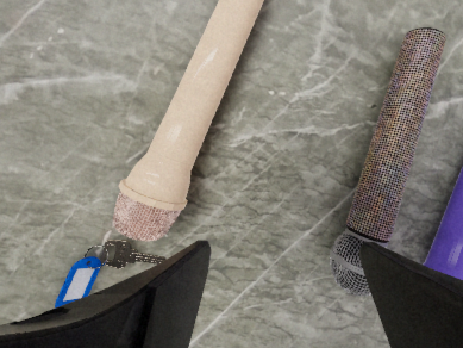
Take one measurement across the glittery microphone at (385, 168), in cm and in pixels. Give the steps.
Real span ≈ 23.4 cm
Edges: (344, 290), (434, 28)
Span in pixels = sqrt((434 - 344)^2 + (290 - 28)^2) = 277 px
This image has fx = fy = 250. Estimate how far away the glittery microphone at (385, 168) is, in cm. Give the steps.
Distance = focal length * real span / span in pixels = 250 * 23.4 / 277 = 21.1 cm
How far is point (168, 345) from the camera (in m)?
0.08
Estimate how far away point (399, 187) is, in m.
0.21
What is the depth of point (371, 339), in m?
0.26
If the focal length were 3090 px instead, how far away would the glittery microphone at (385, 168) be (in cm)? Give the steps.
Distance = focal length * real span / span in pixels = 3090 * 23.4 / 277 = 261.0 cm
